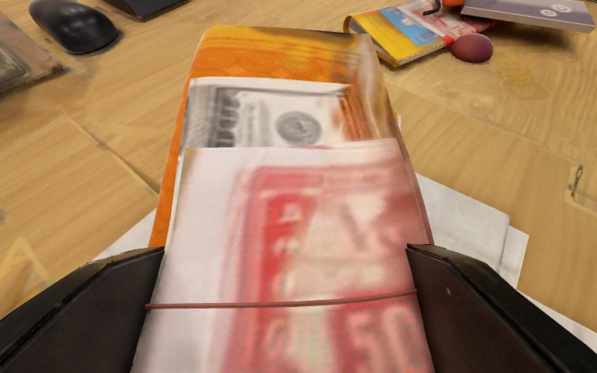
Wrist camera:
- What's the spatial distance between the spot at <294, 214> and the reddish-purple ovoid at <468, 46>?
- Around 10.5 inches.
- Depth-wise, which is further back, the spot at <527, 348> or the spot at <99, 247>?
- The spot at <99, 247>.
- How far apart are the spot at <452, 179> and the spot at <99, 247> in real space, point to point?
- Around 8.8 inches.
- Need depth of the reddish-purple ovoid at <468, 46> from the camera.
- Around 8.8 inches.
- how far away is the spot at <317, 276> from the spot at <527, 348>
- Around 1.6 inches.
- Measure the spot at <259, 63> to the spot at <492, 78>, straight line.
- Around 9.1 inches.
